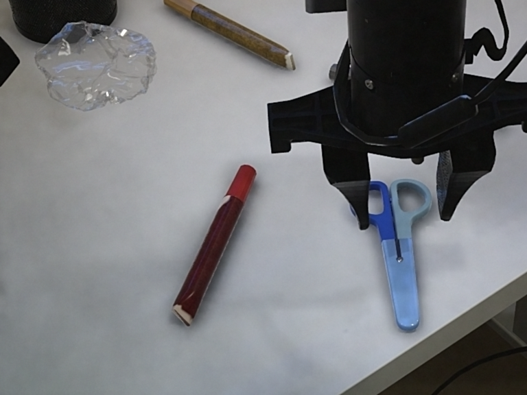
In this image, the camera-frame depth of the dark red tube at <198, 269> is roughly 0.736 m.
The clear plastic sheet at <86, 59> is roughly 0.082 m across.
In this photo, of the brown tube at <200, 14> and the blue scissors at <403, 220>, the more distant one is the brown tube.
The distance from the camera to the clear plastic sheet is 0.875 m.
